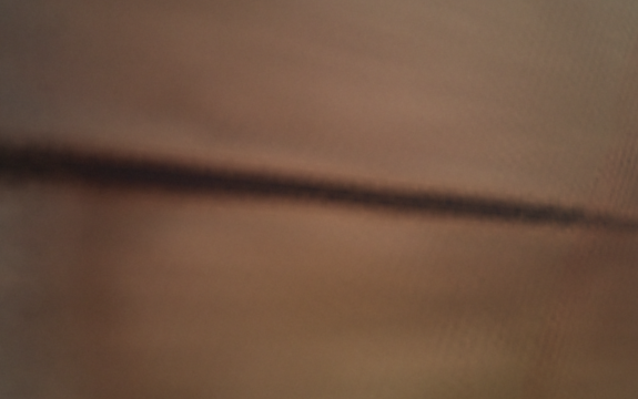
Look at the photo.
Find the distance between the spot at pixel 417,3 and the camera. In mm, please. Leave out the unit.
93
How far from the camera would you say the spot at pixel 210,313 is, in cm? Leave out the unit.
7.3
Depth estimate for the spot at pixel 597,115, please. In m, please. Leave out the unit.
0.112
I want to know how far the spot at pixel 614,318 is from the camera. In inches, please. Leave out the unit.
4.3
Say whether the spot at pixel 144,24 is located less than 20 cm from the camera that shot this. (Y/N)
Y
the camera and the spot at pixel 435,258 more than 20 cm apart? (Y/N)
N
